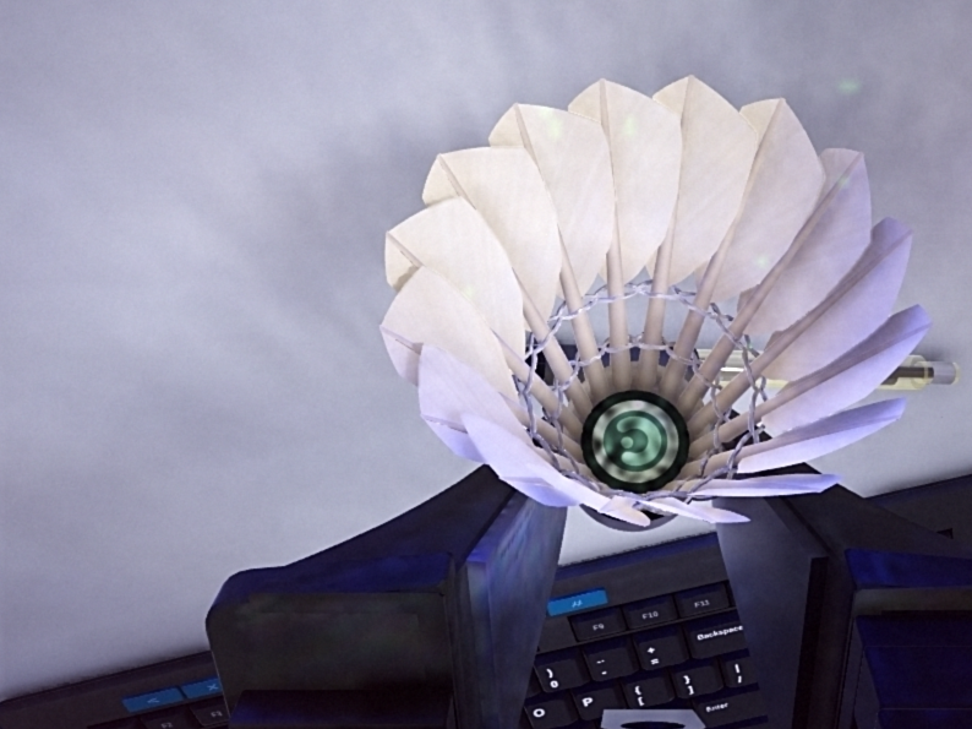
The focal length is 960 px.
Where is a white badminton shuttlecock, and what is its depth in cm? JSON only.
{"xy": [771, 195], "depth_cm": 13.5}
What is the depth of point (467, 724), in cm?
11.5
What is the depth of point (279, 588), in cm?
10.3
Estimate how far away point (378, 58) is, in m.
0.175
